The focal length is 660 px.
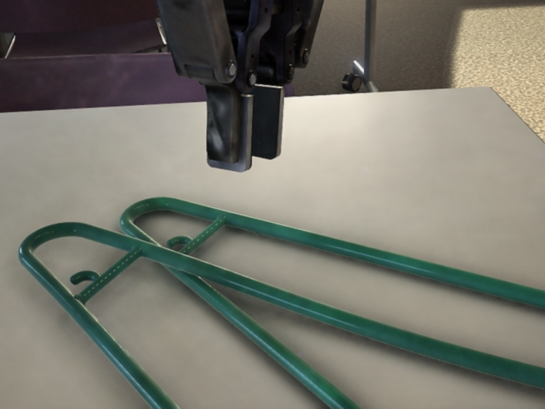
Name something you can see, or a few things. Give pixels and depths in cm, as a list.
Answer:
- green hanger [129, 373]: 28.1 cm

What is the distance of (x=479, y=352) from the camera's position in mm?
292

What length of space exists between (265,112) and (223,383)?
13.3 centimetres

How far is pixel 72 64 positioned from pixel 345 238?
0.441 m

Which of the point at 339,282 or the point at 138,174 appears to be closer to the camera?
the point at 339,282

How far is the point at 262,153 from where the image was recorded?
1.115 ft

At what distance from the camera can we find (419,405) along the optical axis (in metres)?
0.280

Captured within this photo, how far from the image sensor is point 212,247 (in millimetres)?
394

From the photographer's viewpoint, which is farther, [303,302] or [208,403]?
[303,302]

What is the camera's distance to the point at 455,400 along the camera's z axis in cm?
28.2

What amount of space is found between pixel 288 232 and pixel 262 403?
0.127 metres

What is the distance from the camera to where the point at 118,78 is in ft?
2.345

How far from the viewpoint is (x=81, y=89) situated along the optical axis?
72.5 centimetres

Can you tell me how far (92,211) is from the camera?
0.437 m

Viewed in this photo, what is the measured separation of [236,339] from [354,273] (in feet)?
0.267

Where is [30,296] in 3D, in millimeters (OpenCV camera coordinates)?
(-131, 50, 358)

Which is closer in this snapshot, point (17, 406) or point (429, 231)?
point (17, 406)

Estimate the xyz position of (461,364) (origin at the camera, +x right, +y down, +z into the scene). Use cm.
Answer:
(8.3, 7.0, 29.3)
